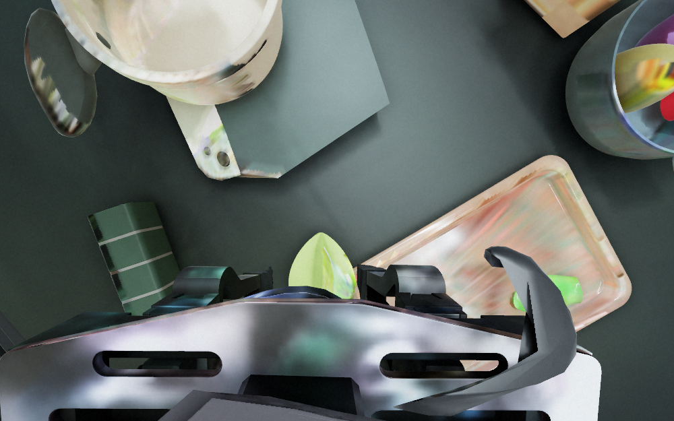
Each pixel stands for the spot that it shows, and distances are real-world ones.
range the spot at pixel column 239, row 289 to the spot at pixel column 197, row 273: 23 millimeters
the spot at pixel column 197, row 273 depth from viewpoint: 105 millimeters
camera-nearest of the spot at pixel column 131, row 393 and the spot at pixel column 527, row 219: the spot at pixel column 131, row 393
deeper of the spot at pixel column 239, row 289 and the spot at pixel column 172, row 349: the spot at pixel column 239, row 289
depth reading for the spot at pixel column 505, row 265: 52 millimeters
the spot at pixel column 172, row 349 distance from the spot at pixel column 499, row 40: 310 millimeters
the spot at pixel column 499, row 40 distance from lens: 244 millimeters
